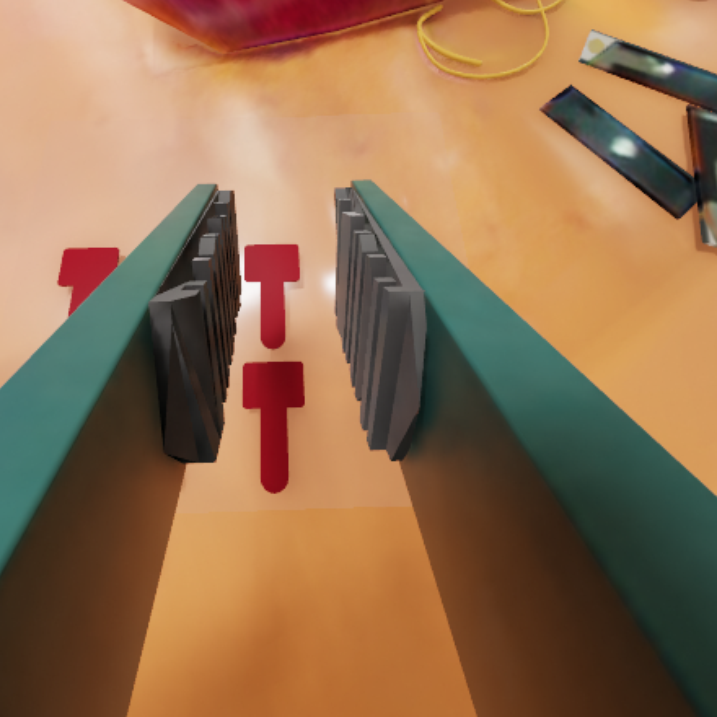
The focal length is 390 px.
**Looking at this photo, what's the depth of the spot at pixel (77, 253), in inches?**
Its depth is about 4 in.

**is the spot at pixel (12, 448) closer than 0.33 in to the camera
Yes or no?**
No

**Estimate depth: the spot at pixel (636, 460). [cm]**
It's roughly 3 cm from the lens.

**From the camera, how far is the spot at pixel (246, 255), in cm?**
I'd say 12 cm.

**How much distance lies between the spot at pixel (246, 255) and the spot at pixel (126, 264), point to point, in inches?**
That's roughly 3 in.

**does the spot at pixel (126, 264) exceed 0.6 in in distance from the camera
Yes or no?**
Yes

